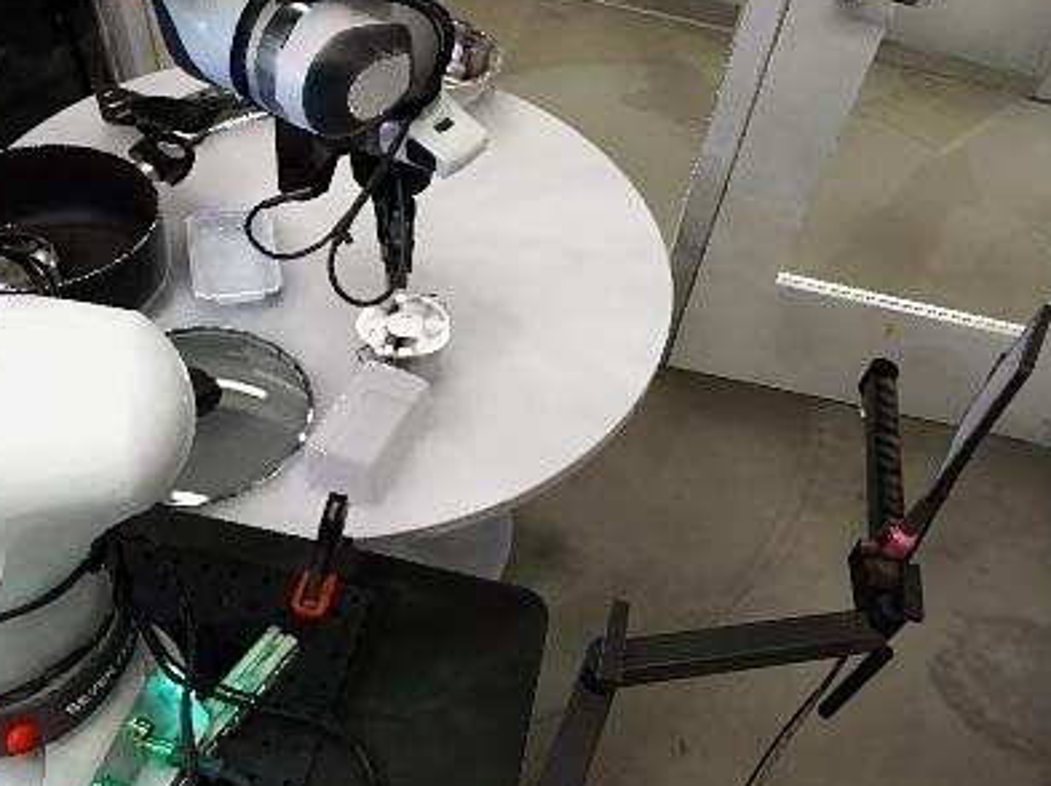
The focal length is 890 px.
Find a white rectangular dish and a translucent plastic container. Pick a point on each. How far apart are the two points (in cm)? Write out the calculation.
White rectangular dish: at (220, 233), depth ≈ 115.2 cm
Translucent plastic container: at (351, 445), depth ≈ 90.9 cm
Difference across the image ≈ 35.1 cm
Depth difference = 115.2 - 90.9 = 24.3 cm
Distance = √(difference across the image² + depth difference²) = √(35.1² + 24.3²) = 42.7 cm
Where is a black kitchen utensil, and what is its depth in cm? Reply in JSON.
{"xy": [159, 116], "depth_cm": 124.3}
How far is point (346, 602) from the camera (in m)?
0.755
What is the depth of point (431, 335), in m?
1.017
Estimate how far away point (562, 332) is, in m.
1.149
